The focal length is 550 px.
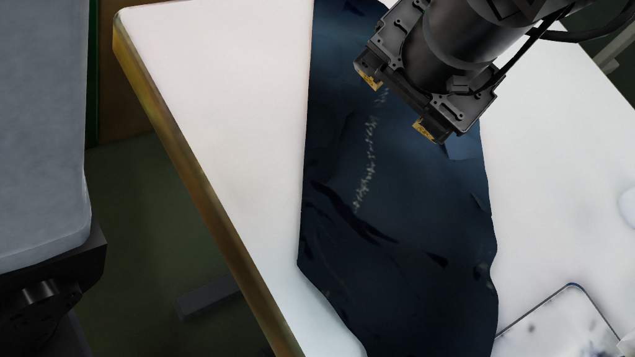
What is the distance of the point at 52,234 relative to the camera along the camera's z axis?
8.96 inches

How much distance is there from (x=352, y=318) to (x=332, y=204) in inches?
4.00

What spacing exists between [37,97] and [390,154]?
1.356ft

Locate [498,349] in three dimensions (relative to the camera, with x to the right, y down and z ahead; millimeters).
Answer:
(161, 152, 488)

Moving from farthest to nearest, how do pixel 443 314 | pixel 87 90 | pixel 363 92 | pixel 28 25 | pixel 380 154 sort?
pixel 87 90, pixel 363 92, pixel 380 154, pixel 443 314, pixel 28 25

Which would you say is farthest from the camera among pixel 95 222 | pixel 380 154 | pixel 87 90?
pixel 87 90

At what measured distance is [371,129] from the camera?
55.5 centimetres

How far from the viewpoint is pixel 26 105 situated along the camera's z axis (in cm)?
16.3

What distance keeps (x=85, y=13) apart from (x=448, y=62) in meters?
0.251

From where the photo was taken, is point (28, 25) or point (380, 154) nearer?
point (28, 25)

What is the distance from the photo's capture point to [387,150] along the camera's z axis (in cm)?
54.8

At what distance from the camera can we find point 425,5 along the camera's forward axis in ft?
1.354

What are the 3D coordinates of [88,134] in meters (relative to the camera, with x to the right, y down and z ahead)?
(-0.523, -0.100, 1.257)

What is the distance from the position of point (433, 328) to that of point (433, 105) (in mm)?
195

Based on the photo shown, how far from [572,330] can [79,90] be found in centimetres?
50.7

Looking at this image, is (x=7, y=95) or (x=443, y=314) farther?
(x=443, y=314)

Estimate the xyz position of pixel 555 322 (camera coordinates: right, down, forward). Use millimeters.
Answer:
(227, 137, 523)

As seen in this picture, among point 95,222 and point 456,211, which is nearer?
point 95,222

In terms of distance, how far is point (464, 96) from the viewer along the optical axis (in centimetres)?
40.2

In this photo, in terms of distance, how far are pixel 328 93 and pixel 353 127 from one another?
45mm

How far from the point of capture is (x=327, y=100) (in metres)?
0.554

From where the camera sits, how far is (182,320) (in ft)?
3.828

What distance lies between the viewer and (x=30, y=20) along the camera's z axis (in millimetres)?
137
